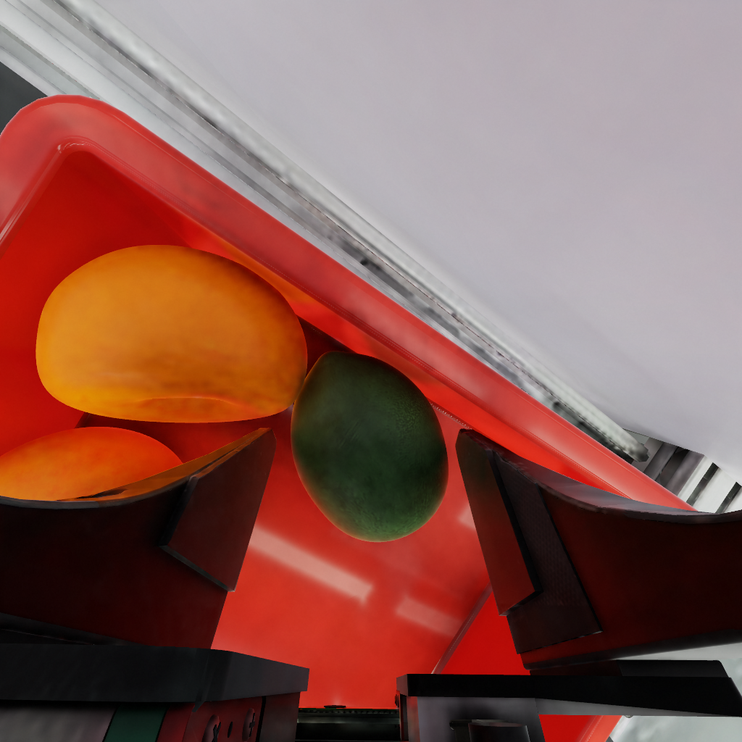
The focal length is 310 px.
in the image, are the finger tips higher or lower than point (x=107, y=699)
In the image, the finger tips appear higher than point (x=107, y=699).

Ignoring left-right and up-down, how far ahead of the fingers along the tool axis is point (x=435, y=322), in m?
Looks like 0.101 m.

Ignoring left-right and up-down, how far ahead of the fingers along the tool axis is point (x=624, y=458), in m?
Looks like 0.062 m.

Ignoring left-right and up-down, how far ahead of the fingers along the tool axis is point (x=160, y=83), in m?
Looks like 0.163 m.

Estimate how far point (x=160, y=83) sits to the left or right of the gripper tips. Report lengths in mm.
It comes to 121 mm left.

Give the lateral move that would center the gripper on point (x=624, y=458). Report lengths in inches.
Something like 8.9 in right.

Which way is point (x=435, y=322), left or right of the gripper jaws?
Right, I think.

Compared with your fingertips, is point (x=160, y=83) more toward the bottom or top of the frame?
Point (x=160, y=83) is nearer the top of the frame than the fingertips.

